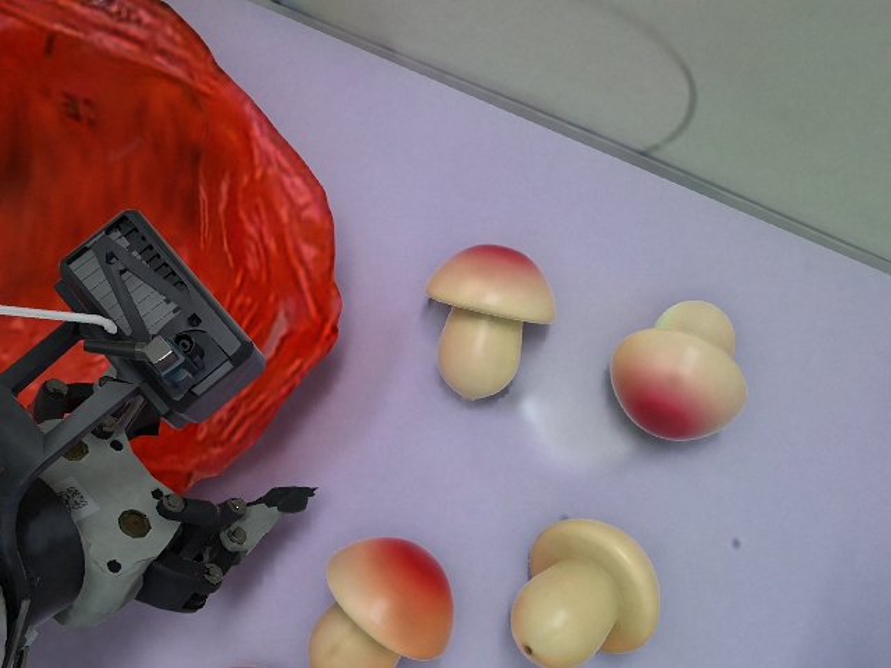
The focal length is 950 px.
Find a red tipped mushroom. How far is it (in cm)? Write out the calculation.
Pixel: (675, 355)
Opposite edges: (662, 314), (693, 439)
Span in pixels = sqrt((693 - 662)^2 + (439 - 314)^2) = 129 px
True span ≈ 6.6 cm
Distance from the camera = focal length * true span / span in pixels = 950 * 6.6 / 129 = 48.6 cm
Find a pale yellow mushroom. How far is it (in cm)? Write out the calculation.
Pixel: (597, 571)
Opposite edges: (585, 519), (585, 662)
Span in pixels = 662 - 519 = 143 px
True span ≈ 6.2 cm
Distance from the camera = focal length * true span / span in pixels = 950 * 6.2 / 143 = 41.2 cm
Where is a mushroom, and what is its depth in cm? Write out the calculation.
Pixel: (371, 621)
Opposite edges: (334, 602), (453, 602)
Span in pixels = 453 - 334 = 119 px
True span ≈ 5.5 cm
Distance from the camera = focal length * true span / span in pixels = 950 * 5.5 / 119 = 43.9 cm
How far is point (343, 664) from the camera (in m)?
0.422
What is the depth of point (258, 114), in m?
0.474
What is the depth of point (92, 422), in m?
0.301
